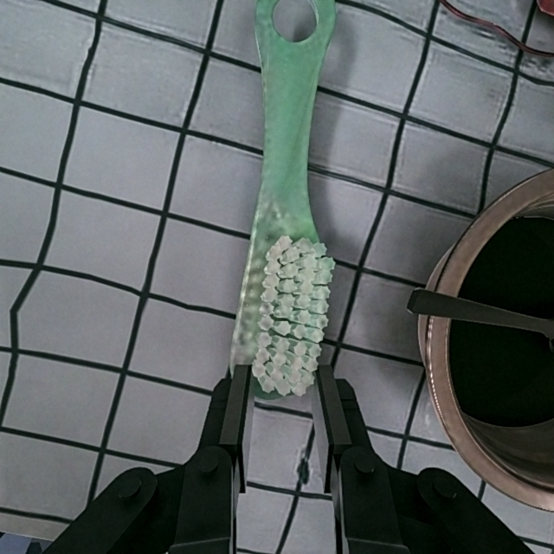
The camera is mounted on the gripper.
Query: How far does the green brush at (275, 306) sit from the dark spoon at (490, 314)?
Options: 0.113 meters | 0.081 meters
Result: 0.081 meters
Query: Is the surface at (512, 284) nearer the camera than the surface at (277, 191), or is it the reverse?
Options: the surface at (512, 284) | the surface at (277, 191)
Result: the surface at (277, 191)
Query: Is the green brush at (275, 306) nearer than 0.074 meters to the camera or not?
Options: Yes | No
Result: No
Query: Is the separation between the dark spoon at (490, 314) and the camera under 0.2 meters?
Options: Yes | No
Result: Yes
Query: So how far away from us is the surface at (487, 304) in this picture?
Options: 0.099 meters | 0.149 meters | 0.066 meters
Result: 0.149 meters
